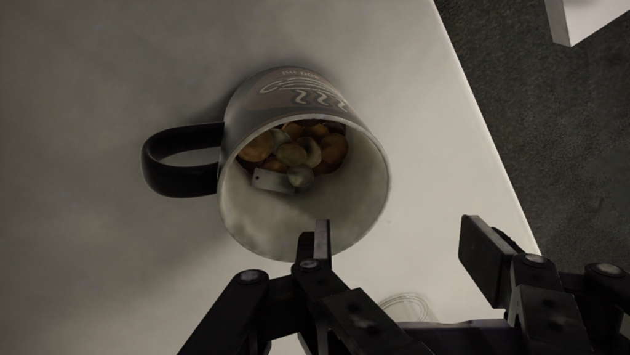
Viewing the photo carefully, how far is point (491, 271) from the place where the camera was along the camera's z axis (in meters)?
0.13

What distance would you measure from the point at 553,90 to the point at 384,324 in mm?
1573

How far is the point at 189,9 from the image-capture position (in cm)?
21.0

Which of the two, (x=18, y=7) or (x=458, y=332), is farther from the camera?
(x=18, y=7)

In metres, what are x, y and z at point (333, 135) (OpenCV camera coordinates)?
(0.012, -0.028, 0.237)

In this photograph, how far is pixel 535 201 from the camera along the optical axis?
1627 millimetres

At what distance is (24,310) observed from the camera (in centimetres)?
30.0

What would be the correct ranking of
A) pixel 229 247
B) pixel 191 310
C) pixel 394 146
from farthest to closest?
pixel 191 310 → pixel 229 247 → pixel 394 146

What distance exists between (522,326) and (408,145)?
212mm

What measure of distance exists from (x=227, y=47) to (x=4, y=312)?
288 millimetres

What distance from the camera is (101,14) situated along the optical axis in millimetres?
203

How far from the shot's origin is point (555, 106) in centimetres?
138.3

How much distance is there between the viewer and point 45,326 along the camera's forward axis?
1.030 ft

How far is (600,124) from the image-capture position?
1465 millimetres

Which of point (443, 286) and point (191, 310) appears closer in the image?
point (191, 310)

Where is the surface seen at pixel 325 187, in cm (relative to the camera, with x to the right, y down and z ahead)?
(0.8, 0.7, 25.2)

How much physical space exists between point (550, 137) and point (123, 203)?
162.2 centimetres
